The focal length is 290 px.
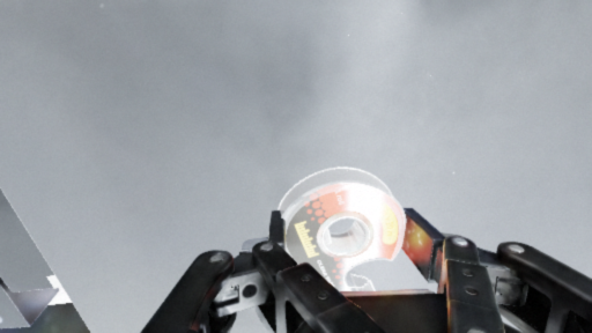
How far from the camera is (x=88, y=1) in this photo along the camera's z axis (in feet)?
0.59

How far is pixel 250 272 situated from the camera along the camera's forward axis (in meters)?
0.11

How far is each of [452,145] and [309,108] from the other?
120mm

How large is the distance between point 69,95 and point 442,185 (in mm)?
295

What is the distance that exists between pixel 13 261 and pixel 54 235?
0.935ft

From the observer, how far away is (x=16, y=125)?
0.696ft

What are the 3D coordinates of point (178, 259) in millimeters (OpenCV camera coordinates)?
(-111, 88, 276)

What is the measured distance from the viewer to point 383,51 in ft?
0.65

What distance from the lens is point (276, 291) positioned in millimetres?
94

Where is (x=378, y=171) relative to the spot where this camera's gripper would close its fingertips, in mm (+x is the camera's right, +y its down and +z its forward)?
(44, -27, 74)

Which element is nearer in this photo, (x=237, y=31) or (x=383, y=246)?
(x=383, y=246)

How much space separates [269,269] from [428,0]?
0.624ft

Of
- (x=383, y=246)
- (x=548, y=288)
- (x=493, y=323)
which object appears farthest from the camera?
(x=383, y=246)

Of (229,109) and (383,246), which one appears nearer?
(383,246)

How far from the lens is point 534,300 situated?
113 millimetres

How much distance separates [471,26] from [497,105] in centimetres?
6.5

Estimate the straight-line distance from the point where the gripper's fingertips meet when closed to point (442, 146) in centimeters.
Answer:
12.3

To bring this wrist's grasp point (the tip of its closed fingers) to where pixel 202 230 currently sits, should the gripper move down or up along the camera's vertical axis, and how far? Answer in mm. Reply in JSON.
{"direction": "down", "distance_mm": 26}

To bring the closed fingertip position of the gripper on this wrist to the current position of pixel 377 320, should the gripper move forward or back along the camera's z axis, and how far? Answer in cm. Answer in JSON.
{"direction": "back", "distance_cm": 8.8}

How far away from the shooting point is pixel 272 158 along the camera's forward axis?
0.23m

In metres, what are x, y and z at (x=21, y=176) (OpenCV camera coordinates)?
(-0.217, 0.008, 0.231)

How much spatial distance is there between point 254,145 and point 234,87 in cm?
4.6

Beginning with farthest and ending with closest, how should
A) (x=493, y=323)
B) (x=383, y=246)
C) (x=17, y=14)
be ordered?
(x=17, y=14)
(x=383, y=246)
(x=493, y=323)

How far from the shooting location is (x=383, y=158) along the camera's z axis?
0.775 feet

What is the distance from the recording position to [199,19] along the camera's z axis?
186mm

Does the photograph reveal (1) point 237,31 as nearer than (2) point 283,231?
No

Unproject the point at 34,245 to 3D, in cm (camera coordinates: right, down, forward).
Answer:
(-37.9, 11.5, 42.2)
